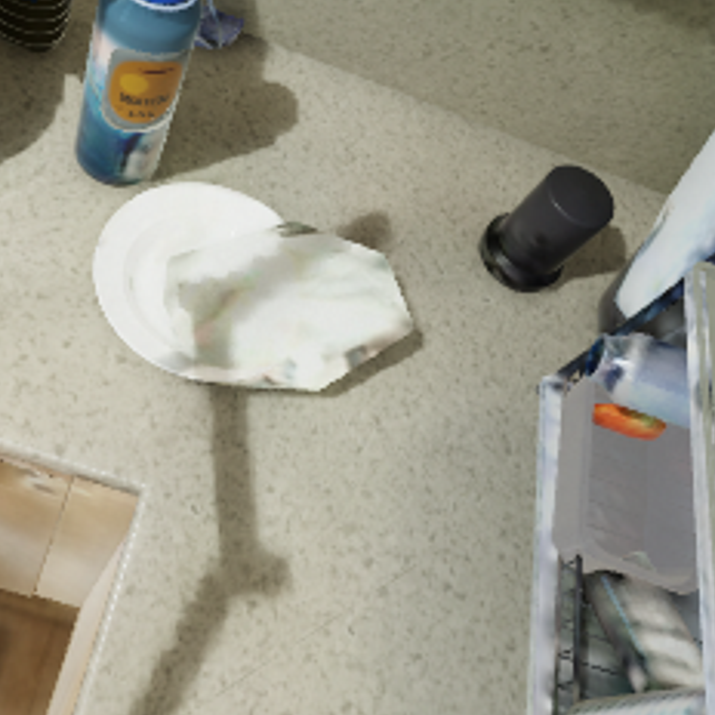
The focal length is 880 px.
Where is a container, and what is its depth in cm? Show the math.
Position in the image: (636, 386)
Edge pixels: (632, 409), (655, 339)
Size in the image = sqrt((655 - 632)^2 + (409 - 339)^2) = 74 px
Actual size: about 6.7 cm
Distance from the camera = focal length * actual size / size in the image = 880 * 6.7 / 74 = 79.7 cm
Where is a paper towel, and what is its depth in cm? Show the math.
Position in the image: (266, 278)
Edge pixels: (182, 341), (394, 278)
Size in the image = sqrt((394 - 182)^2 + (341 - 278)^2) = 221 px
Actual size: about 23.4 cm
Distance from the camera = focal length * actual size / size in the image = 880 * 23.4 / 221 = 93.2 cm
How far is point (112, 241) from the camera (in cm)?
88.5
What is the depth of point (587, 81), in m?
1.08
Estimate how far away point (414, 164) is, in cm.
110.2
